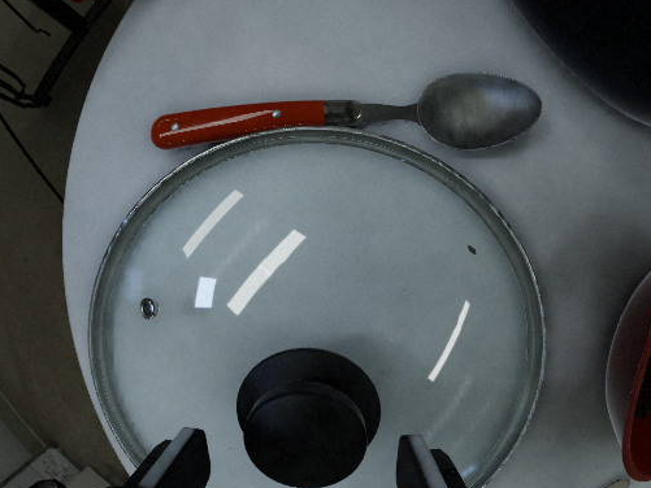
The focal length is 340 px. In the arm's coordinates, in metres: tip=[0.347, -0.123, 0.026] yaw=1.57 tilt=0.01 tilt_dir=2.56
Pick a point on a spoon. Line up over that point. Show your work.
Spoon: pixel (452, 104)
Spot straight below the gripper: (307, 407)
Error right in the picture ≈ 0.071 m
Error up in the picture ≈ 0.139 m
Picture right, in the arm's axes = (cos(yaw), sin(yaw)) = (cos(1.57), sin(1.57)) = (0.001, 1.000)
Picture up, in the arm's axes = (-sin(yaw), cos(yaw)) = (-1.000, 0.001)
Move = error right · picture right + error up · picture up = 0.071 · (0.001, 1.000) + 0.139 · (-1.000, 0.001) = (-0.139, 0.071) m
Target = tip + move = (0.347, -0.123) + (-0.139, 0.071) = (0.208, -0.052) m
Length of the move = √((-0.139)² + 0.071²) = 0.156 m
Lined up before the move (within 0.02 m)? 0.156 ≥ 0.02, so no
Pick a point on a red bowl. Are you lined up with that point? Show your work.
Red bowl: pixel (649, 445)
Spot straight below the gripper: (307, 407)
Error right in the picture ≈ 0.229 m
Error up in the picture ≈ -0.071 m
Picture right, in the arm's axes = (cos(yaw), sin(yaw)) = (cos(1.57), sin(1.57)) = (0.001, 1.000)
Picture up, in the arm's axes = (-sin(yaw), cos(yaw)) = (-1.000, 0.001)
Move = error right · picture right + error up · picture up = 0.229 · (0.001, 1.000) + (-0.071) · (-1.000, 0.001) = (0.071, 0.229) m
Target = tip + move = (0.347, -0.123) + (0.071, 0.229) = (0.418, 0.106) m
Length of the move = √(0.071² + 0.229²) = 0.240 m
Lined up (within 0.02 m)? 0.240 ≥ 0.02, so no
